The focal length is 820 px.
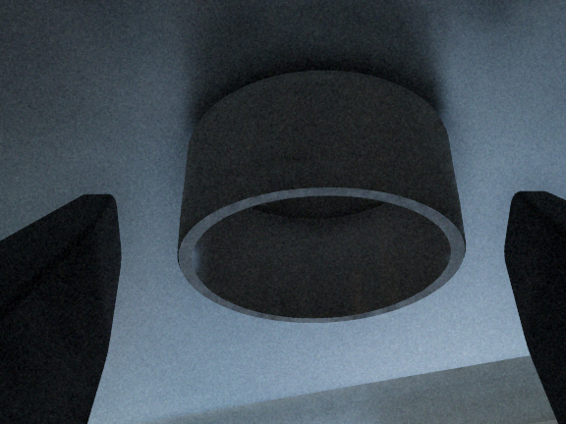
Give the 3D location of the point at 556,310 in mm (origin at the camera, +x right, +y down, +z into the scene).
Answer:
(31, 11, 94)

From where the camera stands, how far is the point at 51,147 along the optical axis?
12.2cm

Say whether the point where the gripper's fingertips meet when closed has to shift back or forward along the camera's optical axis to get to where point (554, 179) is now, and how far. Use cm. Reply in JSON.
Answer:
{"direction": "forward", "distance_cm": 1.9}

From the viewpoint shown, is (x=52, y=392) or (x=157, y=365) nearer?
(x=52, y=392)

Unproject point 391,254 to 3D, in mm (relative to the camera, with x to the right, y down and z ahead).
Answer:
(17, 7, 126)

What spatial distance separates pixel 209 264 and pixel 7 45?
41mm

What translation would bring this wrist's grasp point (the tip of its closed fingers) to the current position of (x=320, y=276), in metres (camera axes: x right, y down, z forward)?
(0.002, 0.008, 0.018)

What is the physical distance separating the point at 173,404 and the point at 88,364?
13.9 cm

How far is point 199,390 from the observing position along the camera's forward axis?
21.8 cm

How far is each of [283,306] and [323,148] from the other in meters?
0.037

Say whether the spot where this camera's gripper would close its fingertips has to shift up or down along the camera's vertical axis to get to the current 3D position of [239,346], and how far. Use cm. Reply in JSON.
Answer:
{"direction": "down", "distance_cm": 2.9}

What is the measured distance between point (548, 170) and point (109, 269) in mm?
70

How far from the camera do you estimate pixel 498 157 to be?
0.125m

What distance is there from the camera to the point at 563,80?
0.360 ft

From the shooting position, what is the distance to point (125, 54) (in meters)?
0.105

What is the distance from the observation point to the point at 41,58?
105 millimetres

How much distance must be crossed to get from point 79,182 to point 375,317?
0.248 ft

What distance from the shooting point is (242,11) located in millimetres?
98

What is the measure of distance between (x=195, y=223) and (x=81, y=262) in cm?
1.7

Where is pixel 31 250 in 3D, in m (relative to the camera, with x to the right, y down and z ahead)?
(-0.026, 0.004, 0.086)

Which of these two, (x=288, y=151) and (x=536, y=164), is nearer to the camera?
(x=288, y=151)

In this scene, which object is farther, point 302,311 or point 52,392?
point 302,311

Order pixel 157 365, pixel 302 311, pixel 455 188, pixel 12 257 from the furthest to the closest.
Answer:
pixel 157 365
pixel 302 311
pixel 455 188
pixel 12 257

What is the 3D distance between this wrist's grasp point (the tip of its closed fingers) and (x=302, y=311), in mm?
20

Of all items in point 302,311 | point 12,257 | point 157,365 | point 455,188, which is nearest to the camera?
point 12,257

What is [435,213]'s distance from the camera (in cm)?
9.9

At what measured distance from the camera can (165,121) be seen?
11.7cm
